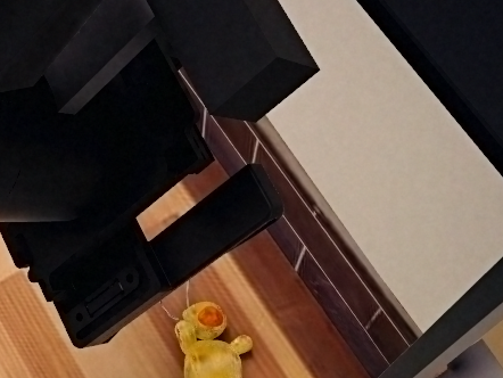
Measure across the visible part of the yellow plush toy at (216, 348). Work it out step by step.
Actual span: about 4.7 cm
Endpoints: (181, 346), (247, 351)
Apparent span = sqrt((247 - 181)^2 + (351 - 346)^2) = 66 px
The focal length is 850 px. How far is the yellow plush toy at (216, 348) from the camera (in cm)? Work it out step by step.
Distance from the camera = focal length * actual span / apparent span = 850 * 4.7 / 66 = 60.5 cm
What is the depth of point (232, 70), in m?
0.23
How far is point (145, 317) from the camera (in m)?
0.61
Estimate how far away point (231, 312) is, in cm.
60.9
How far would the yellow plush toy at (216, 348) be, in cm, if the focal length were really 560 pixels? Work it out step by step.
Distance from the camera = focal length * actual span / apparent span = 560 * 4.7 / 66 = 39.9 cm
